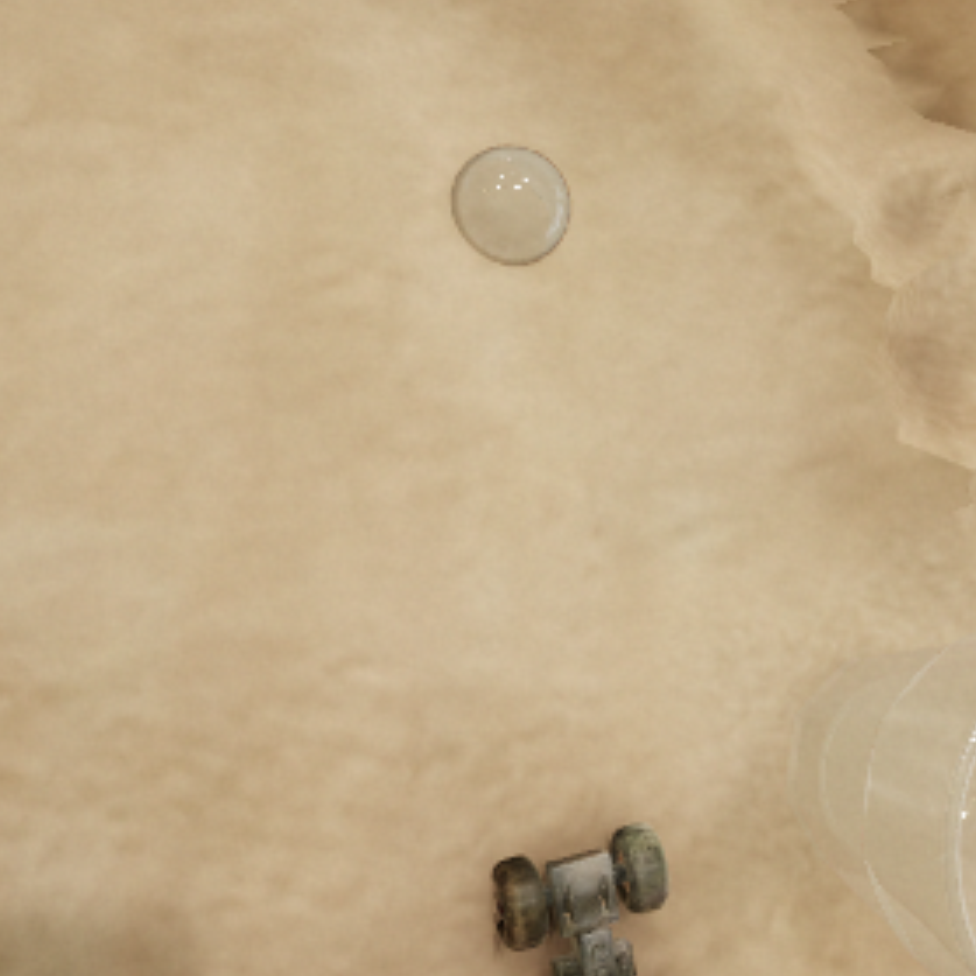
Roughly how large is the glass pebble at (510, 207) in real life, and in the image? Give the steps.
Real span ≈ 1.7 cm
Opposite edges: (510, 146), (510, 264)
Span in pixels = 264 − 146 = 118 px
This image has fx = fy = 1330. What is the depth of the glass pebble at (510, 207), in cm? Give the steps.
Distance = focal length × real span / span in pixels = 1330 × 1.7 / 118 = 19.2 cm
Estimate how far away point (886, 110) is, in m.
0.221
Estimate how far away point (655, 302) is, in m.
0.207
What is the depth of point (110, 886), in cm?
17.0
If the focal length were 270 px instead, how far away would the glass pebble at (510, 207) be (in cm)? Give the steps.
Distance = focal length × real span / span in pixels = 270 × 1.7 / 118 = 3.9 cm
